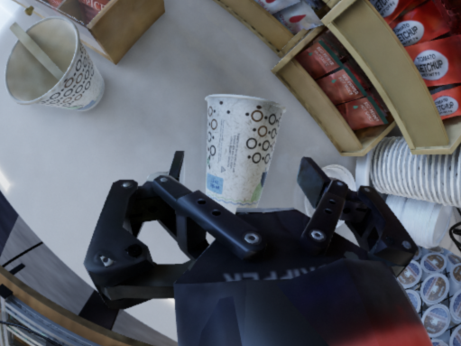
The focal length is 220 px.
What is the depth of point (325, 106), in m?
0.25
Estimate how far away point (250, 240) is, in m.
0.07
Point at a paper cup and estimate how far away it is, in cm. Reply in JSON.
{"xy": [234, 135], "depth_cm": 20.2}
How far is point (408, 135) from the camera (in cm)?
15.5
